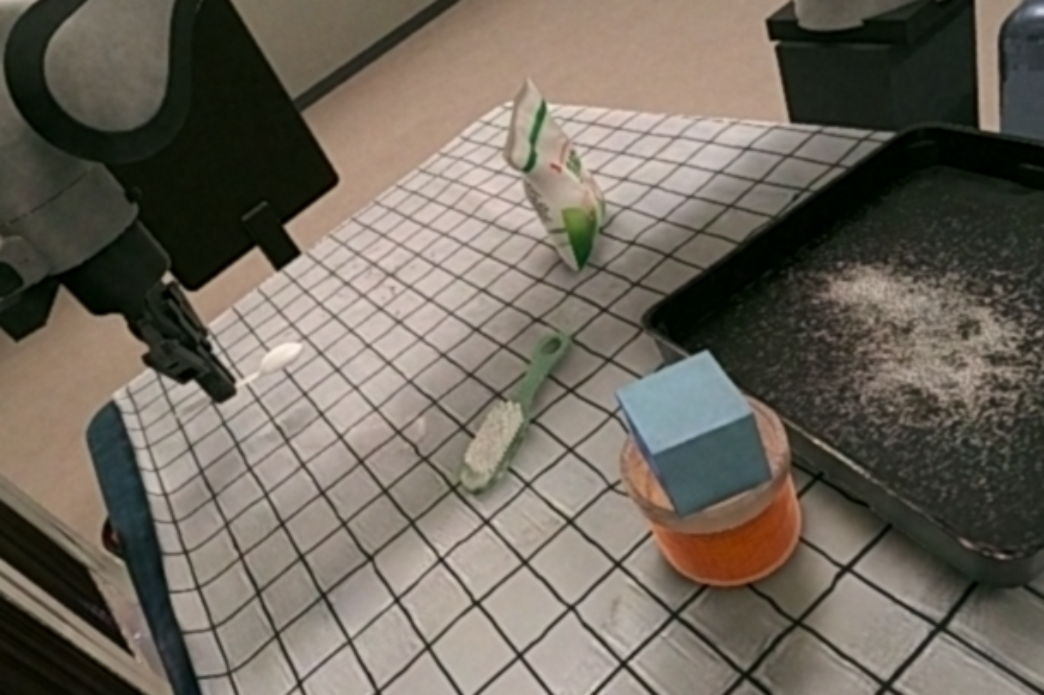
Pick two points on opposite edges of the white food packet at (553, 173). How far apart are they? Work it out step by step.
Actual size ≈ 6.0 cm
Edges: (523, 191), (580, 158)
Apparent size = √((580 − 523)² + (191 − 158)²) = 66 px
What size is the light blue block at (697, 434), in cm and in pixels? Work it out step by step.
Actual size ≈ 6.9 cm
Edges: (668, 367), (726, 498)
Apparent size = √((726 − 668)² + (498 − 367)²) = 143 px
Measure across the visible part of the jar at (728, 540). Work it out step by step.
Actual size ≈ 7.3 cm
Edges: (668, 559), (800, 518)
Apparent size = √((800 − 668)² + (559 − 518)²) = 138 px
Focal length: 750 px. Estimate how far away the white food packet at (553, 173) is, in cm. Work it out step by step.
Depth = focal length × actual size ÷ apparent size = 750 × 6.0 ÷ 66 = 68.2 cm
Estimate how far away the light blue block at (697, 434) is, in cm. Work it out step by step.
Depth = focal length × actual size ÷ apparent size = 750 × 6.9 ÷ 143 = 36.2 cm
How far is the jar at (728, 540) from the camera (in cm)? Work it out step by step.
Depth = focal length × actual size ÷ apparent size = 750 × 7.3 ÷ 138 = 39.7 cm
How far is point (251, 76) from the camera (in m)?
1.439
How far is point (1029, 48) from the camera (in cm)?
66.3
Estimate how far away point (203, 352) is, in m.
0.645
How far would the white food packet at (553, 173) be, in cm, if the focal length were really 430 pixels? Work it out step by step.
Depth = focal length × actual size ÷ apparent size = 430 × 6.0 ÷ 66 = 39.1 cm
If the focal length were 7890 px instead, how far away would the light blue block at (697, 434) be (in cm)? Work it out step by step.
Depth = focal length × actual size ÷ apparent size = 7890 × 6.9 ÷ 143 = 380.7 cm
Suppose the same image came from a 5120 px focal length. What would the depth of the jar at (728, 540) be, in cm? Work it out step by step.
Depth = focal length × actual size ÷ apparent size = 5120 × 7.3 ÷ 138 = 270.8 cm
